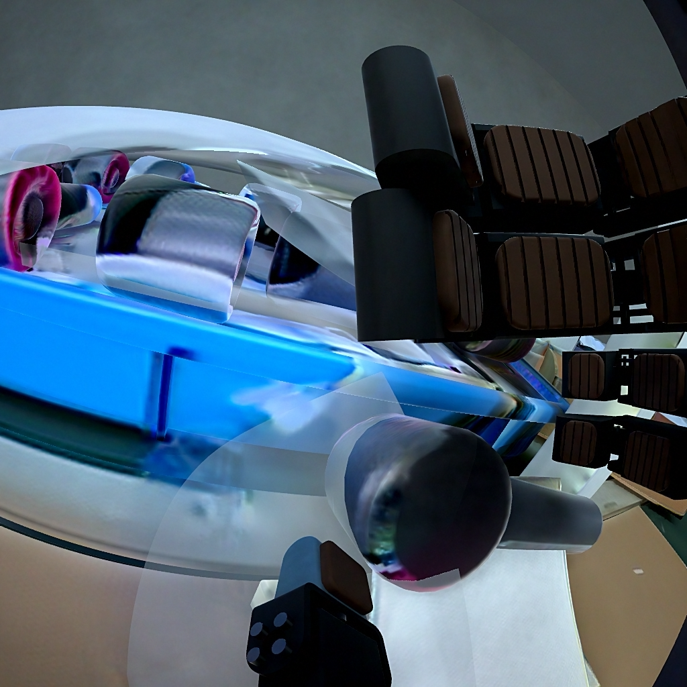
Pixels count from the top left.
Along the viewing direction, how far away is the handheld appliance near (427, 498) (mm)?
90mm.

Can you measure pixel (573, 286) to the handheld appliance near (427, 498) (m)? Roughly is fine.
0.07m.

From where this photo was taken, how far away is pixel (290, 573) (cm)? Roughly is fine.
8cm.

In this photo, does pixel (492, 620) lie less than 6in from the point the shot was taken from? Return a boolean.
True

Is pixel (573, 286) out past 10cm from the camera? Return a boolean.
False

